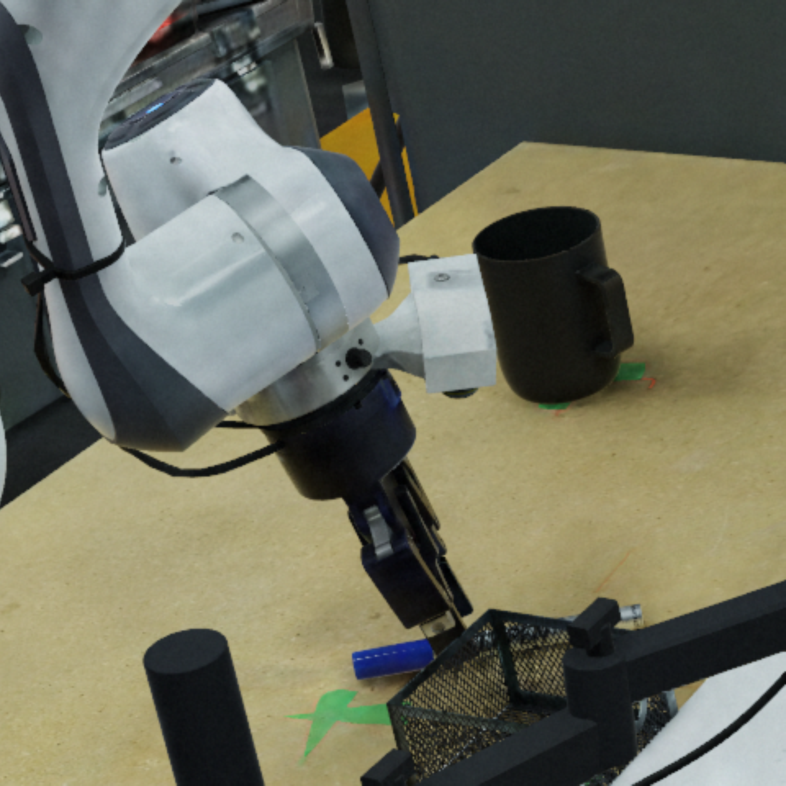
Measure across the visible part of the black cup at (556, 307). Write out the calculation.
Real size: about 12.9 cm
Edges: (534, 208), (578, 399)
Size in the image = sqrt((578 - 534)^2 + (399 - 208)^2) = 196 px
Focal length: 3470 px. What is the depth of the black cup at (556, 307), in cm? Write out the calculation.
Depth = focal length * real size / size in the image = 3470 * 12.9 / 196 = 228.4 cm
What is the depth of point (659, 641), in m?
1.371
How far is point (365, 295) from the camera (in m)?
1.726
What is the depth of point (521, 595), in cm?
199.4
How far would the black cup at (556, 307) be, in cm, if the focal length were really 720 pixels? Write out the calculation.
Depth = focal length * real size / size in the image = 720 * 12.9 / 196 = 47.4 cm
